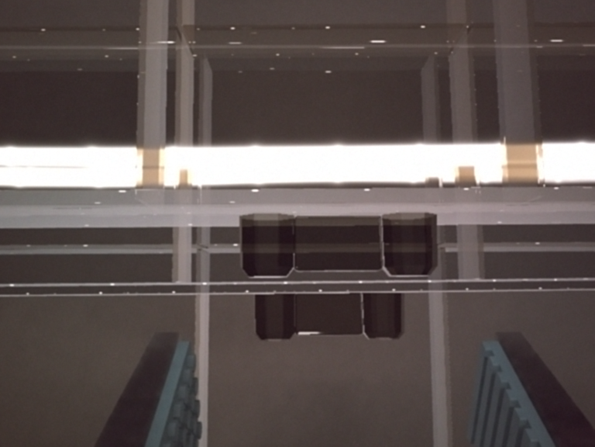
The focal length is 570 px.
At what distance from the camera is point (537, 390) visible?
0.292 ft

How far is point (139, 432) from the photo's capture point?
81 mm

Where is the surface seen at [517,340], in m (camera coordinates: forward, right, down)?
(0.101, 0.039, 0.021)

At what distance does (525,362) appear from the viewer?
95mm

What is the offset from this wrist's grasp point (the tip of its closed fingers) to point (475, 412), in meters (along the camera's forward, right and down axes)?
(-0.002, 0.026, 0.005)

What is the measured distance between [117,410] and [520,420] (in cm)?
6.0

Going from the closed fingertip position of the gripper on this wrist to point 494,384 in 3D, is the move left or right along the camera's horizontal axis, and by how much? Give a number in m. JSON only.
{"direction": "right", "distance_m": 0.026}

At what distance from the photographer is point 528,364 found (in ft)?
0.312

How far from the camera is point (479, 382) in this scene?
0.103 metres

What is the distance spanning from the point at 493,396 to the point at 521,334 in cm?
1.3

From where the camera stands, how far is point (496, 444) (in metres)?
0.095

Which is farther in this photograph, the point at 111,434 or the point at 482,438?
the point at 482,438

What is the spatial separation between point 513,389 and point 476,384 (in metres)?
0.015

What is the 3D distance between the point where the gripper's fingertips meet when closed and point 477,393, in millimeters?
26

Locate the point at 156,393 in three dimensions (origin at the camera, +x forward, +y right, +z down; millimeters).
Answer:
(89, -22, 26)

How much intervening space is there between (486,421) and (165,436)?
5.6 centimetres

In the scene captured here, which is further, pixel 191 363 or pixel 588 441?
pixel 191 363

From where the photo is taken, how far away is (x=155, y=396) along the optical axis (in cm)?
8.8

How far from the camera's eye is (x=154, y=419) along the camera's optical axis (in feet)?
0.278

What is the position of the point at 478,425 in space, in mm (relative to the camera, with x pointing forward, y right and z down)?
(104, 33, 37)

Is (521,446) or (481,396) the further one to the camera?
(481,396)

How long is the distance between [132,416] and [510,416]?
0.058 meters

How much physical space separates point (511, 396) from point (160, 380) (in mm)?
55

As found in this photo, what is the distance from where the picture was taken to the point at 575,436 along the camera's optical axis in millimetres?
80
